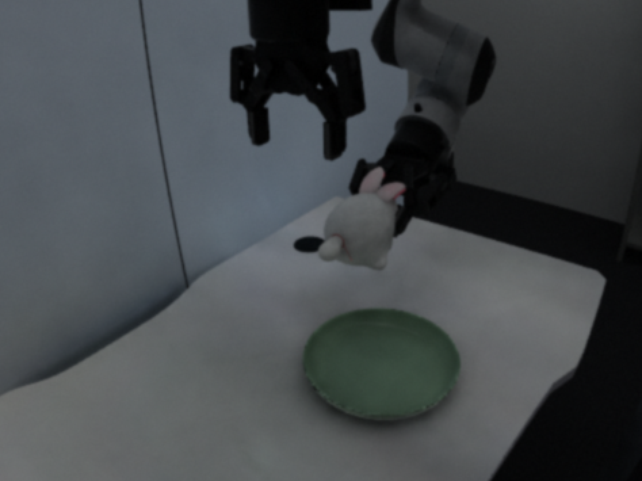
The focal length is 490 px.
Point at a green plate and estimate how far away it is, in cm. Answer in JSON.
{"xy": [401, 354], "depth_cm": 62.4}
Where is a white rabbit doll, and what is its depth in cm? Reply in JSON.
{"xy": [367, 239], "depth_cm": 55.7}
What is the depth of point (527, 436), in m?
1.296
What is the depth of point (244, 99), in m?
0.483
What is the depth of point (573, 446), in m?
1.228
